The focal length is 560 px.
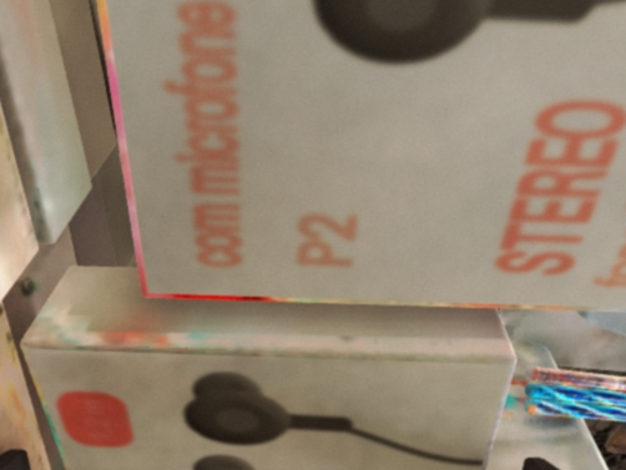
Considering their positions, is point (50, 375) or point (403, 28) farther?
point (50, 375)

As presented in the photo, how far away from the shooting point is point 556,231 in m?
0.071

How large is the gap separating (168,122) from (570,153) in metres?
0.045

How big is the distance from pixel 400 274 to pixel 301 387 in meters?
0.026

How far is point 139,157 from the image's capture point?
0.065 metres

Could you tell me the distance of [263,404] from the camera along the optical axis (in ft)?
0.293

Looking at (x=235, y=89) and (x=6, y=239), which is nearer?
(x=235, y=89)

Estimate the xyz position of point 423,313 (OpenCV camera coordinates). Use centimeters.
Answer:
(1.8, 1.3, 9.1)

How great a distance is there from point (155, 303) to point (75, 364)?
0.015m

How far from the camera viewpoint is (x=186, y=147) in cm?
6.4

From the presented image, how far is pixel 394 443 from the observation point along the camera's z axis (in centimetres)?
9.4

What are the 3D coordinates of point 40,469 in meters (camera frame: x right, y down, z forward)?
(-0.060, 0.051, 0.119)

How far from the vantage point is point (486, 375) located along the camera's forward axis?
0.085 m

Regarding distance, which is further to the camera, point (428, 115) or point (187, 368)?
point (187, 368)

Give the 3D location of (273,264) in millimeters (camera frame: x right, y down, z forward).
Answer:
(-5, 4, 73)

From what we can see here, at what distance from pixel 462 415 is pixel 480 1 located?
0.203 ft

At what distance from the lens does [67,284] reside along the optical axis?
96mm

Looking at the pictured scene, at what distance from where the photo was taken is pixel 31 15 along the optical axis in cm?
9.3

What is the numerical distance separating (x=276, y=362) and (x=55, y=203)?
52mm

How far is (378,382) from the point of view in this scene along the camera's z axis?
0.283 ft
